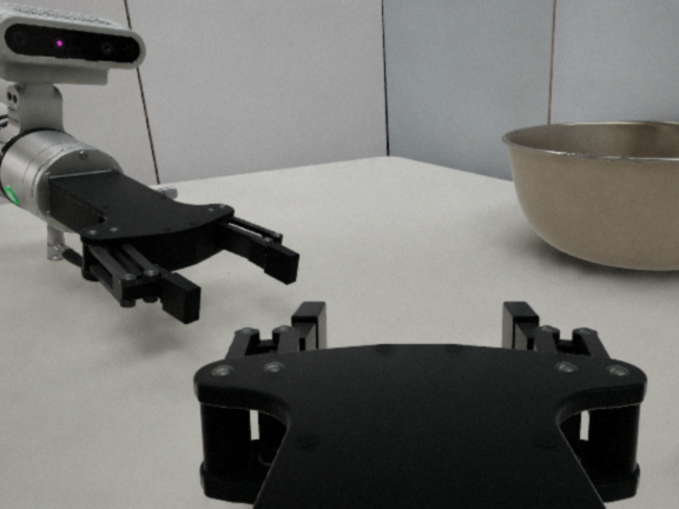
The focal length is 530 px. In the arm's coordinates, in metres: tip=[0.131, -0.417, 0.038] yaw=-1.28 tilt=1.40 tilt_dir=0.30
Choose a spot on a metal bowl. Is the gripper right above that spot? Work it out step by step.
Metal bowl: at (631, 173)
Going straight down, the gripper lands at: (419, 489)
Offset right in the image ≈ 0.136 m
Offset up in the image ≈ 0.168 m
Image right, in the arm's axes = (cos(yaw), sin(yaw)) = (cos(-1.28), sin(-1.28)) = (0.287, -0.958)
Image up, in the arm's axes = (-sin(yaw), cos(yaw)) = (0.958, 0.287)
Move = offset right × image right + offset up × image up = 0.136 × (0.287, -0.958) + 0.168 × (0.958, 0.287) = (0.200, -0.082) m
Target = tip + move = (0.131, -0.417) + (0.200, -0.082) = (0.331, -0.499) m
Length of the move = √(0.200² + (-0.082)²) = 0.216 m
Lined up (within 0.02 m)? 0.216 ≥ 0.02, so no
